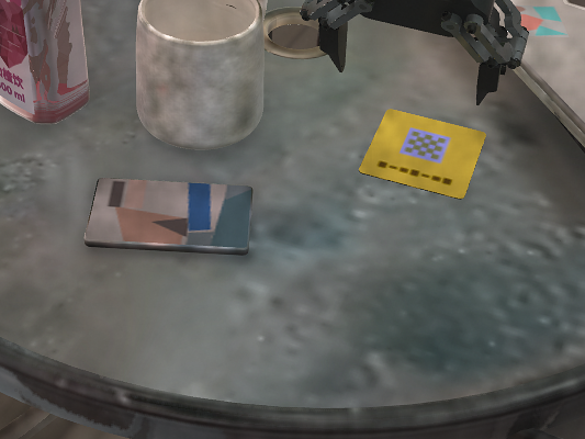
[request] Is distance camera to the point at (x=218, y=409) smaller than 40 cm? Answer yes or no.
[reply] No.
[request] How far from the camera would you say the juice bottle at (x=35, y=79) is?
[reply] 79.0 cm.
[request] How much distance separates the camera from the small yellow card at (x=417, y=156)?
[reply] 81.7 cm.
